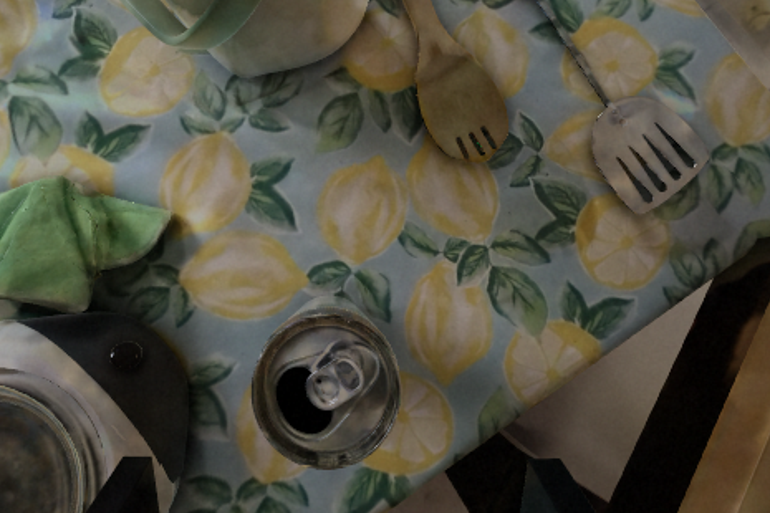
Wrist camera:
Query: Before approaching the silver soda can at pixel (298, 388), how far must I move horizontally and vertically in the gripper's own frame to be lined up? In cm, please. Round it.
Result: Left: 2cm, down: 2cm
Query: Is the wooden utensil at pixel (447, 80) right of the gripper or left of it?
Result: Right
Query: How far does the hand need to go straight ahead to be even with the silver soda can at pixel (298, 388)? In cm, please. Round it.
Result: 5cm
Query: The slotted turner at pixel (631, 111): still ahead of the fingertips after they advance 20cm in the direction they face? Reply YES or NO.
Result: YES
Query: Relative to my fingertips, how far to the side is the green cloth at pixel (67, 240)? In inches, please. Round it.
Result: Left: 7in
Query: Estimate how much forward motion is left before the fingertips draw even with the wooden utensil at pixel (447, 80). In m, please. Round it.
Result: 0.25m
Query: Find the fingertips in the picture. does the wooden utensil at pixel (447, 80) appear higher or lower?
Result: Higher
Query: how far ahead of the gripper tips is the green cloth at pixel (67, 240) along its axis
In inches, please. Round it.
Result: 6in
